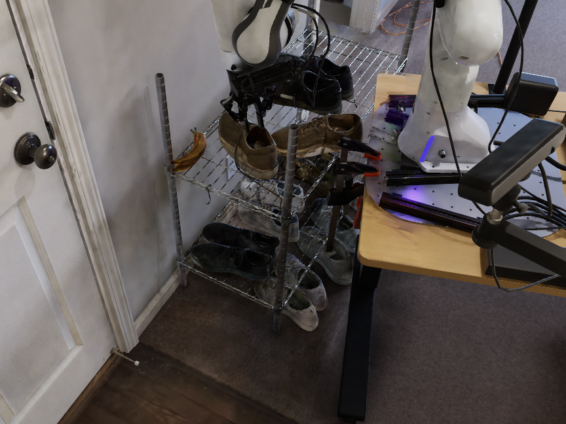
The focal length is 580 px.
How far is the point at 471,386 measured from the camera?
187.0cm

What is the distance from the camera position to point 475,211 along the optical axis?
1286mm

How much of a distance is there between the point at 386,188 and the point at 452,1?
1.404 feet

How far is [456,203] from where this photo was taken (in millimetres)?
1299

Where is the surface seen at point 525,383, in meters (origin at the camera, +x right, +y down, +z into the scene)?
(0.777, 0.551, 1.887)

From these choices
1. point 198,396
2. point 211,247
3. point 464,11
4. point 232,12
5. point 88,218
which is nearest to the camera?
point 464,11

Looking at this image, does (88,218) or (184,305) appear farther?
(184,305)

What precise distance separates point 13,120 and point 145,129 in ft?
1.507

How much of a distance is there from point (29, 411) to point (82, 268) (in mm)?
405

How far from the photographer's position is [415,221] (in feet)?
4.129

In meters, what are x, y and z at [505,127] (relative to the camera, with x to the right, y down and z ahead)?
(0.560, -0.212, 1.486)

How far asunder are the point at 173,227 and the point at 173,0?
29.02 inches

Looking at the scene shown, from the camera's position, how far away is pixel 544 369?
6.315 ft

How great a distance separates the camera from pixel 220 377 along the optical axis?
1.846 m

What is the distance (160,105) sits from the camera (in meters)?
1.491

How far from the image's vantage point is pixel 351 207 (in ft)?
7.840

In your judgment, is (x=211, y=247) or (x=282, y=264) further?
(x=211, y=247)

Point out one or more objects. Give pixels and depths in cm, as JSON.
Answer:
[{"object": "metal wire shelf rack", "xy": [280, 287], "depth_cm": 177.3}, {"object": "brown shoe", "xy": [251, 150], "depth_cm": 160.2}, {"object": "black shoe", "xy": [220, 262], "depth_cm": 191.2}]
